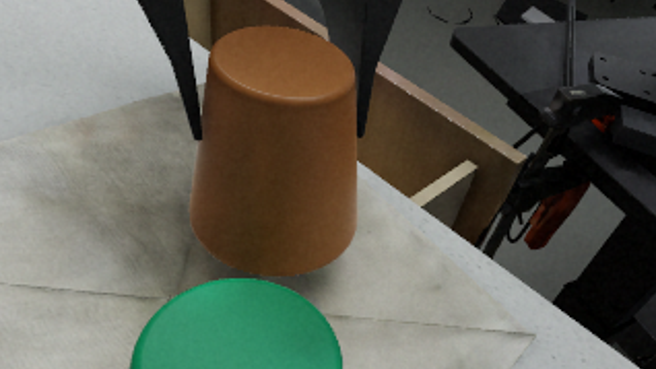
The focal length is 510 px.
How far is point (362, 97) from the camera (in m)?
0.214
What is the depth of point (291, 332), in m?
0.141
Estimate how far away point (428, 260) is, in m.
0.286
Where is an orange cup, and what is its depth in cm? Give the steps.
Position in the image: (252, 161)
Edges: (274, 27), (274, 275)
Span in the image = 275 - 27 = 248 px
Real span: about 9.9 cm
Depth = focal length * real span / span in the image = 510 * 9.9 / 248 = 20.4 cm
